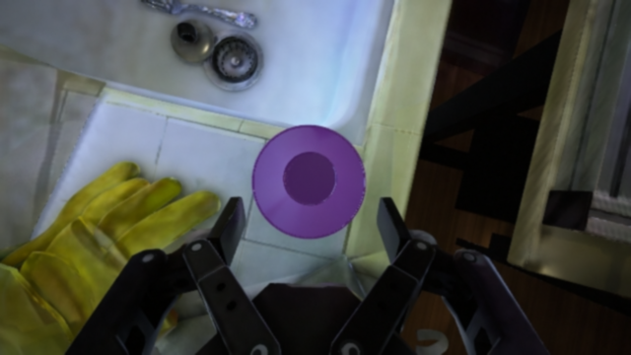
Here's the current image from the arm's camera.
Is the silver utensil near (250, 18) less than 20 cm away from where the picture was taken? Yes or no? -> no
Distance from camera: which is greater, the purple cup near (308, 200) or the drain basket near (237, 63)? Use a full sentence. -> Of the purple cup near (308, 200) and the drain basket near (237, 63), the one sitting further away is the drain basket.
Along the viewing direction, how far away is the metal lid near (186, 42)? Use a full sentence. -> The picture puts the metal lid near (186, 42) at a depth of 41.7 cm.
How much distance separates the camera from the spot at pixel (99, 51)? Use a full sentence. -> Along the camera's viewing axis, the spot at pixel (99, 51) is 39.9 cm out.
